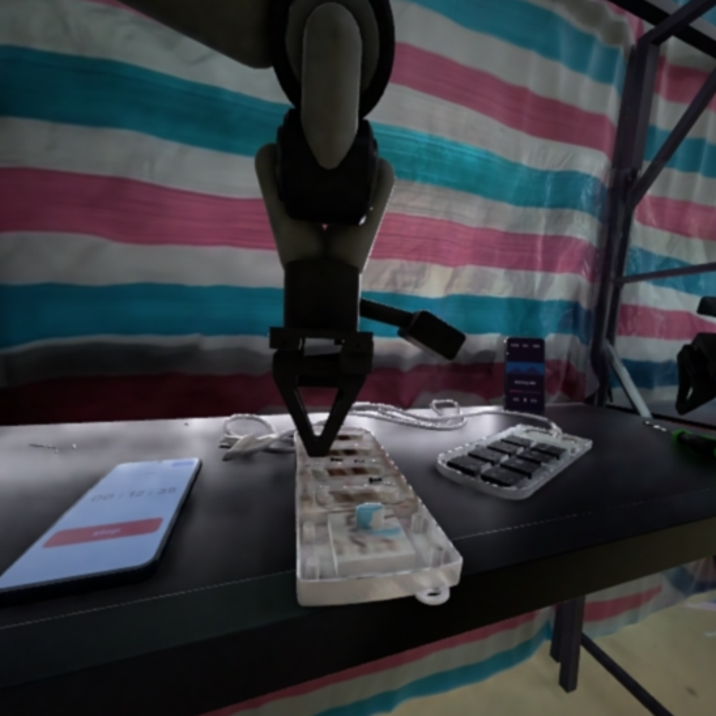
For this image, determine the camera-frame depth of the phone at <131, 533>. 195 millimeters
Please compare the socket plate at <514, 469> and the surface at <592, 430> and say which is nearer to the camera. The socket plate at <514, 469>
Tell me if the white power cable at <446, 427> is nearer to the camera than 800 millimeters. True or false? True
